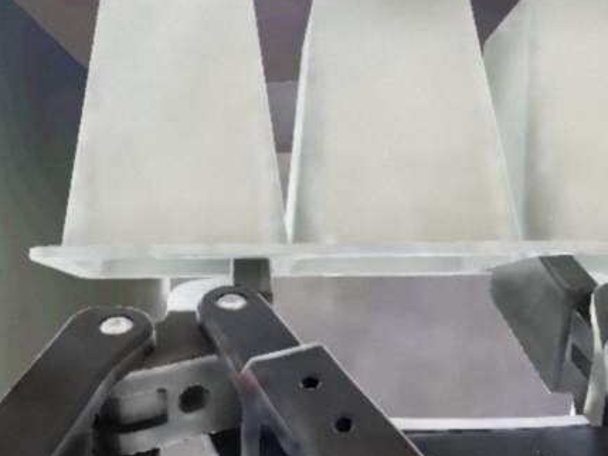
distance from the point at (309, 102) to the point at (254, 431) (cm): 6.7
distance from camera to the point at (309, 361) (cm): 9.9
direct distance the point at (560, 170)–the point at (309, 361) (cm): 7.0
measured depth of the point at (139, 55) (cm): 14.3
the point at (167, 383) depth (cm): 11.6
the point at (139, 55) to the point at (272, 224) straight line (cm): 4.2
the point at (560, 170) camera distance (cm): 14.3
